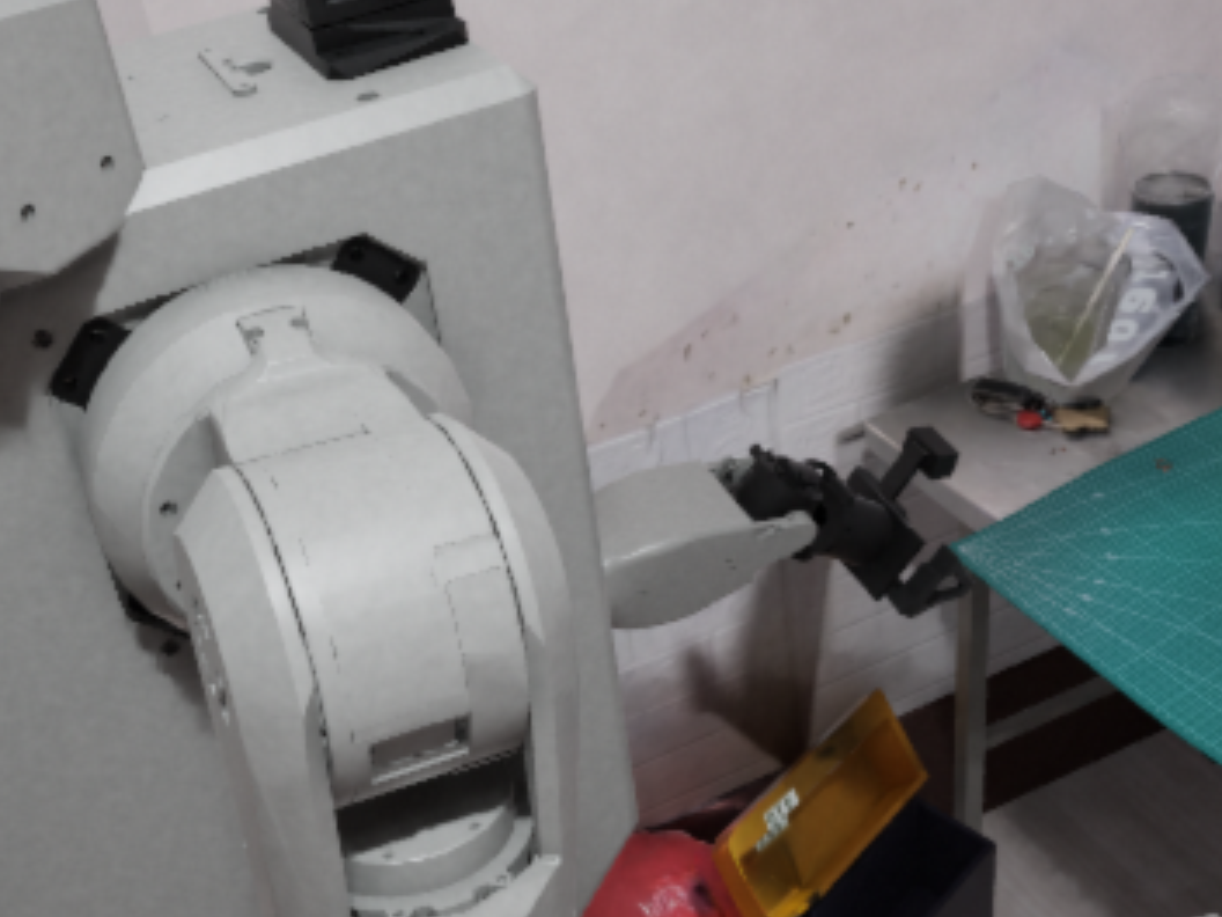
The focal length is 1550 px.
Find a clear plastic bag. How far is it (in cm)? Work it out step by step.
Pixel: (1150, 310)
Edge pixels: (1052, 399), (1116, 212)
Apparent size = √((1116 − 1052)² + (399 − 212)²) = 198 px
Real size ≈ 21.1 cm
Depth = focal length × real size / apparent size = 1550 × 21.1 / 198 = 165.2 cm
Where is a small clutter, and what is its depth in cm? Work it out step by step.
Pixel: (1032, 404)
Edge pixels: (972, 396), (1107, 424)
Apparent size = √((1107 − 972)² + (424 − 396)²) = 138 px
Real size ≈ 14.3 cm
Depth = focal length × real size / apparent size = 1550 × 14.3 / 138 = 160.6 cm
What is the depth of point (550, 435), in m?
0.68
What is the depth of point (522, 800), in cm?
57.2
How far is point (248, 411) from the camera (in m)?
0.54
